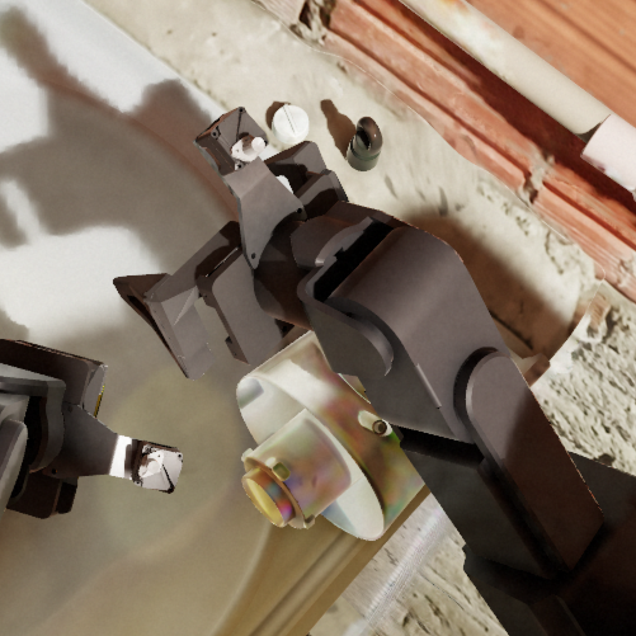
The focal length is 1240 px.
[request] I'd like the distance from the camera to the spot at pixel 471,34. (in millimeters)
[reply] 736
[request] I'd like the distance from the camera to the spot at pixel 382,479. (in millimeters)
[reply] 738
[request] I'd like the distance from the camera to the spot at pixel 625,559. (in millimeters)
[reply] 723
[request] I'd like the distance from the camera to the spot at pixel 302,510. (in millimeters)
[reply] 744
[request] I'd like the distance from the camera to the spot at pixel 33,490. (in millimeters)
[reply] 772
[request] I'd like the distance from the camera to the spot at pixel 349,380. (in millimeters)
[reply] 752
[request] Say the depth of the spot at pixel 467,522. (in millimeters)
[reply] 717
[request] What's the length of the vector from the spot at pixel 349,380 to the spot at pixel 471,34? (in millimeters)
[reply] 220
